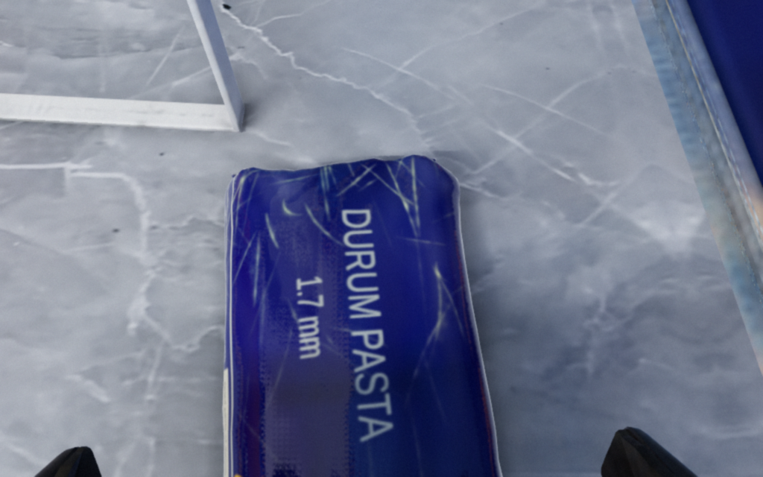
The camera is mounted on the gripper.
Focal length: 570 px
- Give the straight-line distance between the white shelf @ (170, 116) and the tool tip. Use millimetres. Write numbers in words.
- One hundred sixty millimetres
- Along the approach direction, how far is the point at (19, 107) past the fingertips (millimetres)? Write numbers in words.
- One hundred forty-eight millimetres
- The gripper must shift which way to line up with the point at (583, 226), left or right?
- Right
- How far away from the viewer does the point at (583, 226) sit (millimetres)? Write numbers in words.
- Two hundred four millimetres
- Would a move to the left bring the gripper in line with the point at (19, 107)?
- Yes
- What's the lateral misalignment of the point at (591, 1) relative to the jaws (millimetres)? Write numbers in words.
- Right one hundred three millimetres
